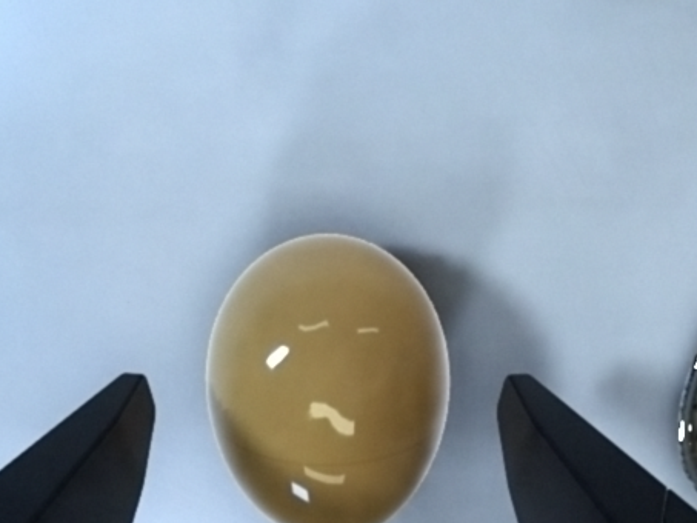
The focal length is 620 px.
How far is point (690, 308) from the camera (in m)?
0.137
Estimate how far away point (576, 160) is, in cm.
12.8
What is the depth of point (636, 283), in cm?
13.5
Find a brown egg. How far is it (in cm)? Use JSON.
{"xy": [305, 380], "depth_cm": 9.2}
